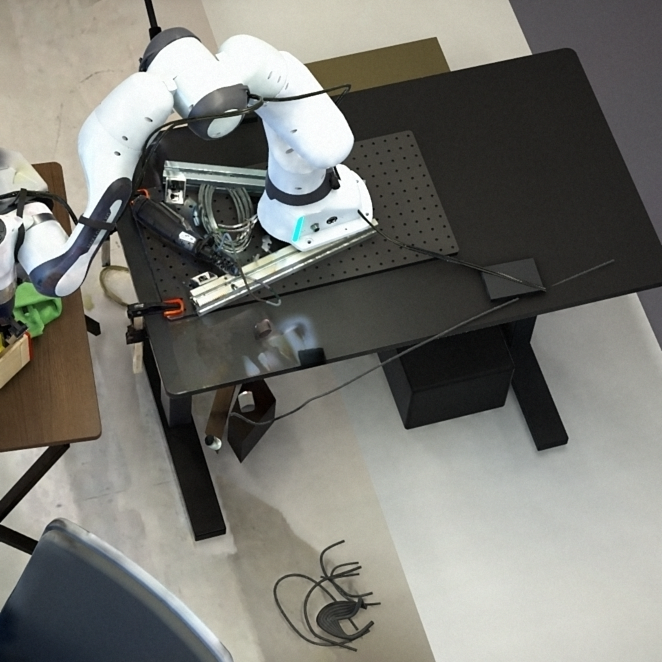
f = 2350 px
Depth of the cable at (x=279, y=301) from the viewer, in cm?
449 cm.

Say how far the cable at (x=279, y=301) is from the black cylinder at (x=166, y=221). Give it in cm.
29 cm.

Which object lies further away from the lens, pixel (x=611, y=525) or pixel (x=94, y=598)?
Pixel (x=611, y=525).

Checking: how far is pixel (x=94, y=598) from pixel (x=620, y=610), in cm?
148 cm.

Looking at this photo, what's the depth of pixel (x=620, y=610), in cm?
508 cm.

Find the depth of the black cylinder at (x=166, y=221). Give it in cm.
459 cm.

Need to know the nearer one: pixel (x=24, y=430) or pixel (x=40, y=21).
Pixel (x=24, y=430).

